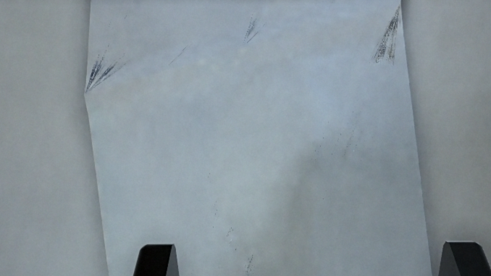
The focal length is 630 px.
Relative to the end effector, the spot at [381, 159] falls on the right.
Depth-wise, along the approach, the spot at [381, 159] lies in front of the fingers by 1.5 in.
